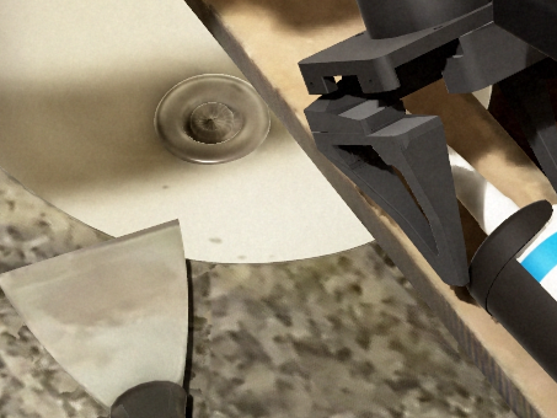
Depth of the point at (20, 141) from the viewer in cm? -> Roughly 108.7 cm
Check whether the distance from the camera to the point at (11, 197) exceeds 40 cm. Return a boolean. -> True
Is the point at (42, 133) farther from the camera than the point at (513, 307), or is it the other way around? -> The point at (42, 133)
